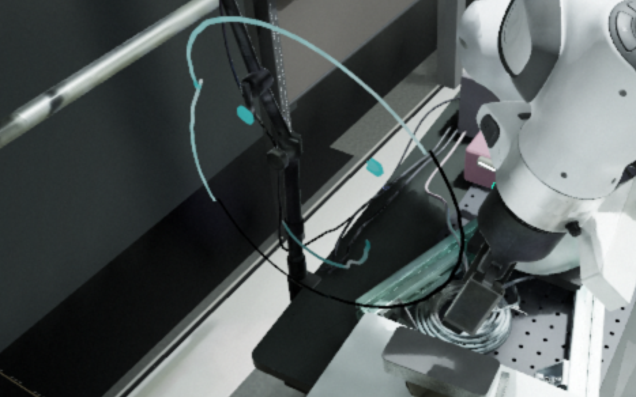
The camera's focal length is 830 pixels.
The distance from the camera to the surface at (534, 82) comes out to 0.630 m.
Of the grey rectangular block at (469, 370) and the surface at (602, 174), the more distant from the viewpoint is the grey rectangular block at (469, 370).
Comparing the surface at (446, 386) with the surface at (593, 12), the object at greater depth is the surface at (446, 386).
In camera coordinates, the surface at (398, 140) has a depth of 2.742 m.
